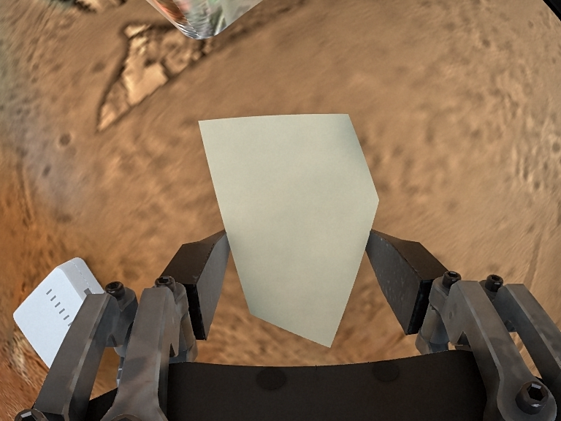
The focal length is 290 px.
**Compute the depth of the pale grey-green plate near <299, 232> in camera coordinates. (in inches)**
4.7 in

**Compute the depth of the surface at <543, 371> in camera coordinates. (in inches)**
1.2 in

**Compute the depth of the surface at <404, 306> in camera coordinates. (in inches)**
3.2 in

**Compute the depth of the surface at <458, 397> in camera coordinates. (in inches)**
1.3 in

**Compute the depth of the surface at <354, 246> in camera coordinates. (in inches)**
4.8 in

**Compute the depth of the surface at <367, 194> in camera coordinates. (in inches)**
4.7 in

